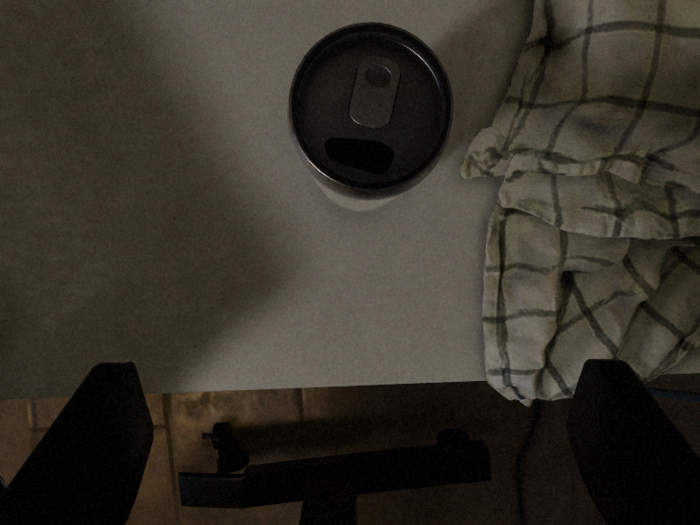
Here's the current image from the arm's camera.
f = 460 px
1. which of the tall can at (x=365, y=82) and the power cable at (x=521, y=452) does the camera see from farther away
power cable
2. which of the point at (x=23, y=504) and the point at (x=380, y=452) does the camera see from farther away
point at (x=380, y=452)
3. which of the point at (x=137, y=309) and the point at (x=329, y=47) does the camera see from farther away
point at (x=137, y=309)
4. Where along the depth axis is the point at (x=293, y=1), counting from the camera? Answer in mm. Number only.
294
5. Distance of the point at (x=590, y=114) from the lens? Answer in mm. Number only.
270
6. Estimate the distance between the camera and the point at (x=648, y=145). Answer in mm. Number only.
273
